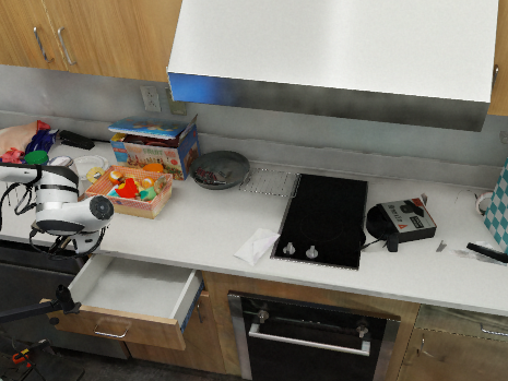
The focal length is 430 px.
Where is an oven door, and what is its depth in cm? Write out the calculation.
Position in the image: (274, 361)
Endpoints: (237, 347), (386, 372)
Size in the image = √((386 - 237)² + (372 - 347)²) = 151 px
Actual size ≈ 60.0 cm
Distance from the camera = focal length · actual size / size in the image = 430 · 60.0 / 151 = 170.9 cm
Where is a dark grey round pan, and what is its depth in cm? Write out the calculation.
Position in the image: (239, 165)
Endpoints: (189, 170), (248, 170)
Size in the image = 248 - 189 = 59 px
Actual size ≈ 24.3 cm
Distance from the camera = focal length · actual size / size in the image = 430 · 24.3 / 59 = 177.1 cm
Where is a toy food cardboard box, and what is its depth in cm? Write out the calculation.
Position in the image: (176, 155)
Endpoints: (113, 149), (199, 147)
Size in the image = √((199 - 113)² + (149 - 147)²) = 86 px
Actual size ≈ 33.7 cm
Distance from the camera = focal length · actual size / size in the image = 430 · 33.7 / 86 = 168.5 cm
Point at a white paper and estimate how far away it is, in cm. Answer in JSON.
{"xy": [263, 239], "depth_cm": 149.8}
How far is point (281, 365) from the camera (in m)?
1.770
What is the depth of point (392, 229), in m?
1.474
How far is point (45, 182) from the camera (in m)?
1.106
